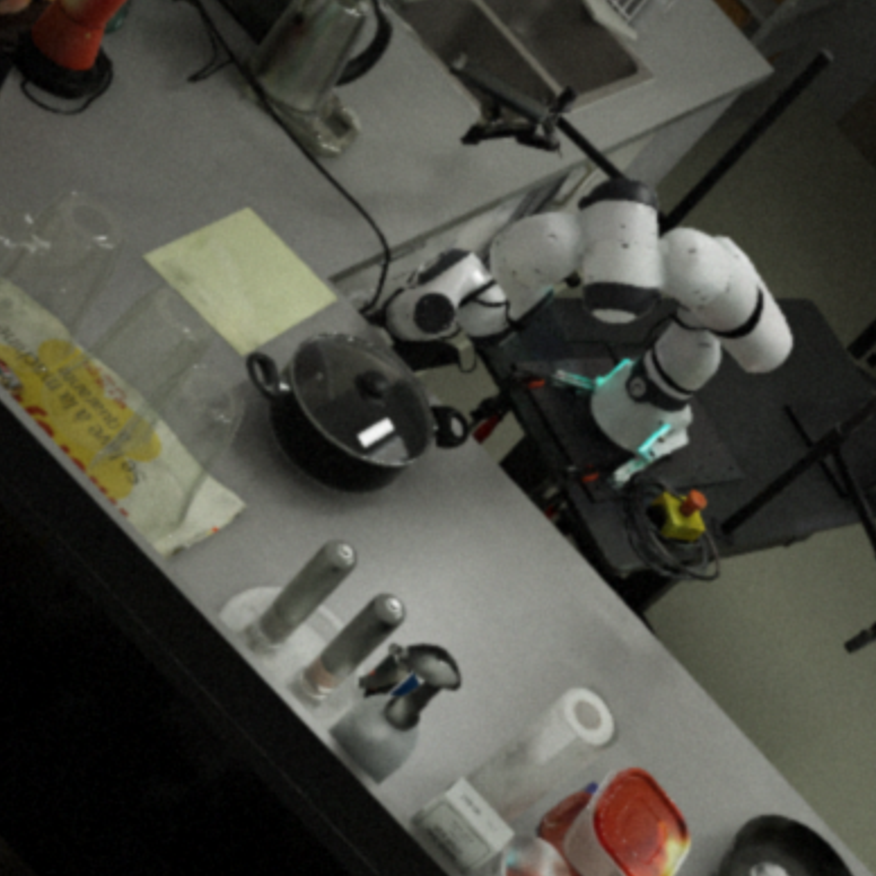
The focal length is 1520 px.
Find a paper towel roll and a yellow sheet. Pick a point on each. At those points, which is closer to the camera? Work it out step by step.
Paper towel roll: pixel (542, 755), depth ≈ 199.9 cm
Yellow sheet: pixel (233, 274), depth ≈ 242.7 cm
Compare the depths: 199.9 < 242.7
Closer: paper towel roll
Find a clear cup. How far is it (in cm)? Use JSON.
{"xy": [28, 312], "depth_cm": 200.3}
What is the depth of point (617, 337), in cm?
301.8
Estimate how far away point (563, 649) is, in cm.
245.9
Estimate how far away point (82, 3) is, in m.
2.285
